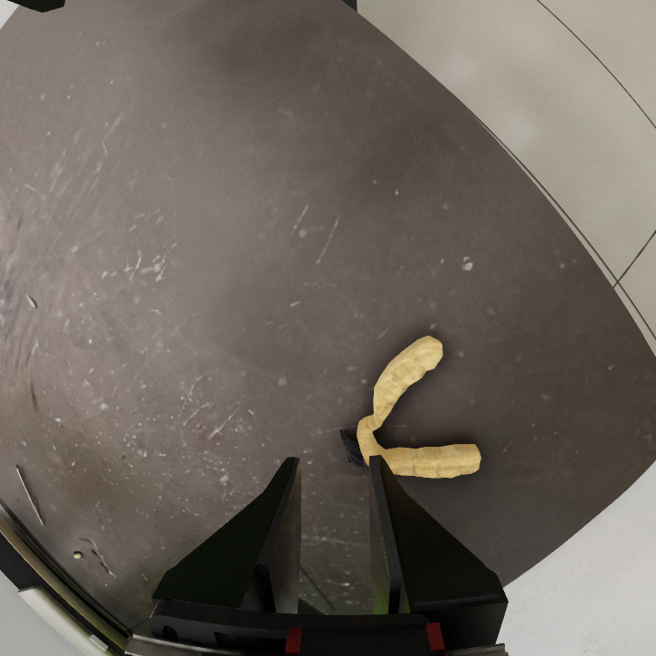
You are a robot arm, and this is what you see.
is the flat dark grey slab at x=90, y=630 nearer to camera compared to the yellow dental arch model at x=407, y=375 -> No
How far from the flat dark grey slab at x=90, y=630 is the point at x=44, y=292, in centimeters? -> 24.4 centimetres
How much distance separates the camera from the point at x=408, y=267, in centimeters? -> 18.8 centimetres
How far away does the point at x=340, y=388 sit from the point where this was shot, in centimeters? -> 19.9 centimetres
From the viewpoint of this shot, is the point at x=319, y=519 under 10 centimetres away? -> No
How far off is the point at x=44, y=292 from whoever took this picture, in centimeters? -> 20.6 centimetres
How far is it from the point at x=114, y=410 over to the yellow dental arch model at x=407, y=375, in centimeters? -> 15.7 centimetres
